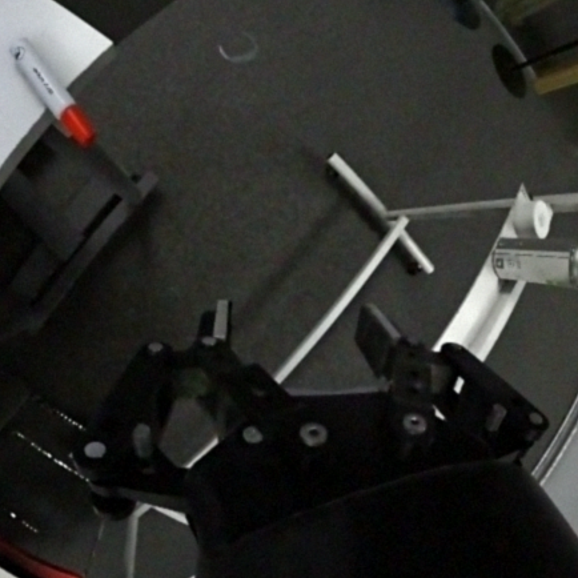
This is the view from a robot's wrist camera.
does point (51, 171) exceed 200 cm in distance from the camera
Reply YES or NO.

NO

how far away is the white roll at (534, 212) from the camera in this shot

Somewhere near 42.5 cm.

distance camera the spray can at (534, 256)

It's roughly 38.1 cm from the lens.

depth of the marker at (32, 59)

Depth: 14.6 cm.

